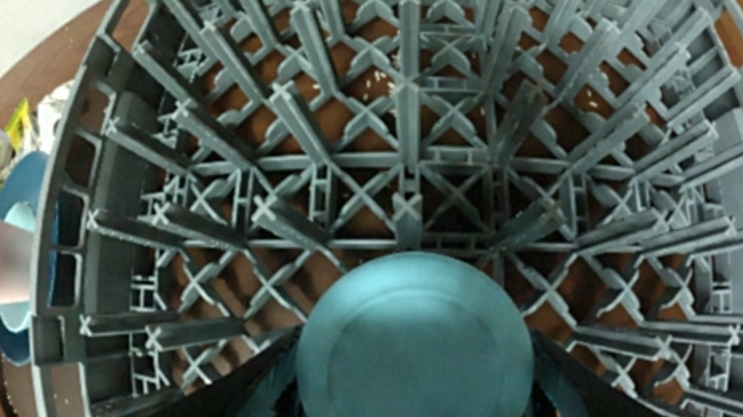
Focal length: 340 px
the grey dishwasher rack at <138, 132> left-right relation to gripper = left
the grey dishwasher rack at <138, 132> approach depth from fingertips = 8.0 cm
